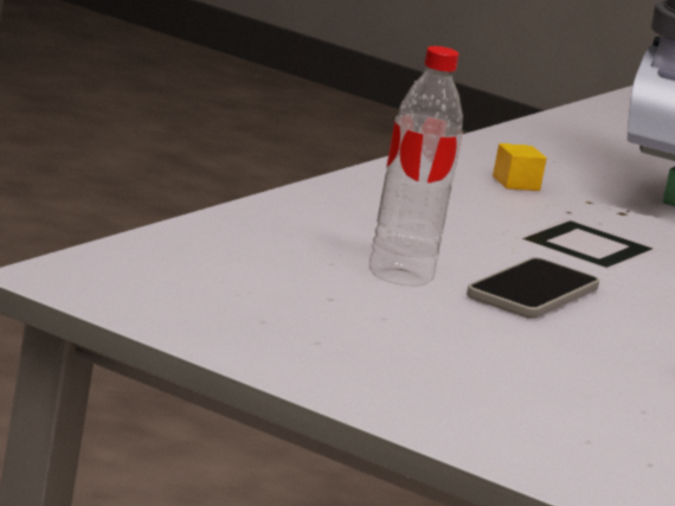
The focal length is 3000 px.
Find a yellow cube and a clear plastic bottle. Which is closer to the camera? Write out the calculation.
Yellow cube: pixel (518, 158), depth ≈ 318.8 cm
Clear plastic bottle: pixel (437, 101), depth ≈ 277.4 cm
Depths: 277.4 < 318.8
Answer: clear plastic bottle
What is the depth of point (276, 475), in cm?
430.8
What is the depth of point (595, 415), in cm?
258.8
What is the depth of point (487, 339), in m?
2.73
